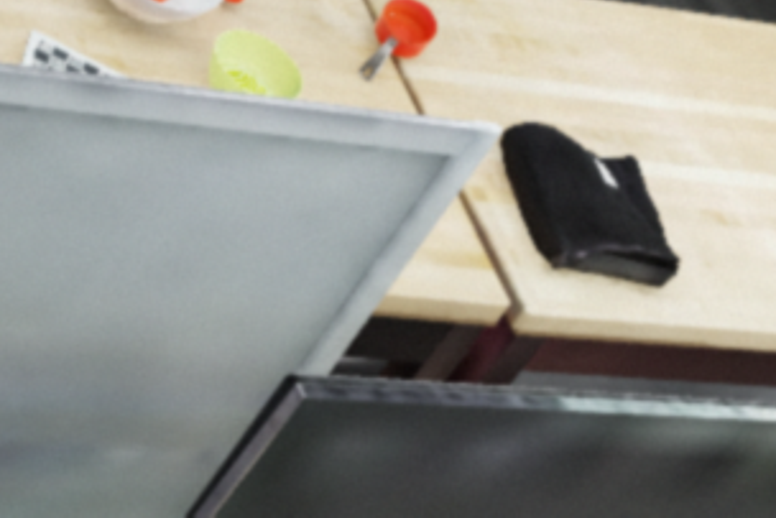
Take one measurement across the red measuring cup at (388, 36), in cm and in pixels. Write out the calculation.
Real size: about 6.2 cm
Endpoints: (375, 23), (410, 58)
Apparent size = sqrt((410 - 375)^2 + (58 - 23)^2) = 49 px
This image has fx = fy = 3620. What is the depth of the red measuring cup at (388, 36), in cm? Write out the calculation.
Distance = focal length * real size / apparent size = 3620 * 6.2 / 49 = 458.0 cm
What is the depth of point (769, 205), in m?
4.76
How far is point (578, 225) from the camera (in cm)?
440.9
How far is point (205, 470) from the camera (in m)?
4.02
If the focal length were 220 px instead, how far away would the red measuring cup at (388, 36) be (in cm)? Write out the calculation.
Distance = focal length * real size / apparent size = 220 * 6.2 / 49 = 27.8 cm
